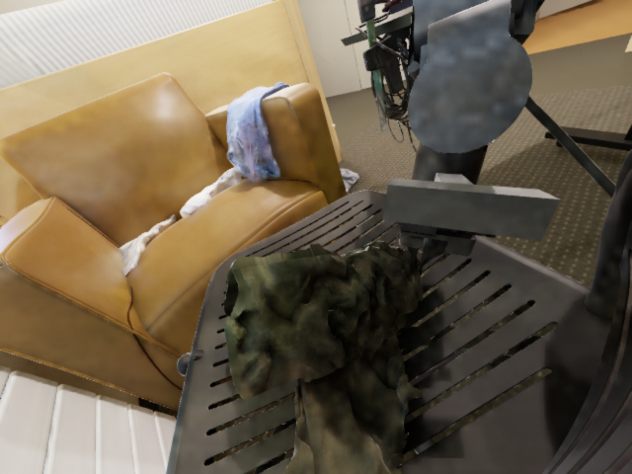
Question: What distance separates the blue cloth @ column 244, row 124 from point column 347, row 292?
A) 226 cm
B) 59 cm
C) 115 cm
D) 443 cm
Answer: B) 59 cm

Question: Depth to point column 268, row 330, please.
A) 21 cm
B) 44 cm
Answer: A) 21 cm

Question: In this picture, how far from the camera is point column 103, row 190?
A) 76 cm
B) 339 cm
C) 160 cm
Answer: A) 76 cm

